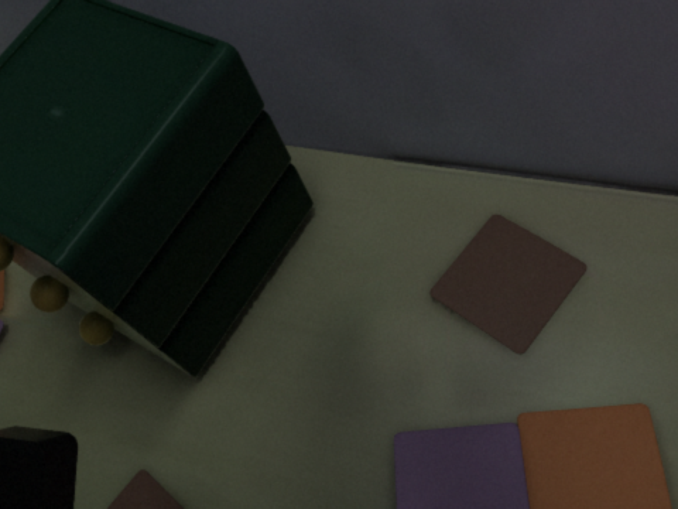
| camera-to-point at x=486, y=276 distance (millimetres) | 643 |
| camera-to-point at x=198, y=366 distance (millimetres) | 650 |
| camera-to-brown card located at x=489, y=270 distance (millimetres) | 645 |
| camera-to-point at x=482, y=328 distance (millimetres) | 622 |
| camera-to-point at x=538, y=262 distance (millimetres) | 639 |
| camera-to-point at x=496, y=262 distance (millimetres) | 647 |
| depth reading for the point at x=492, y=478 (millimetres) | 562 |
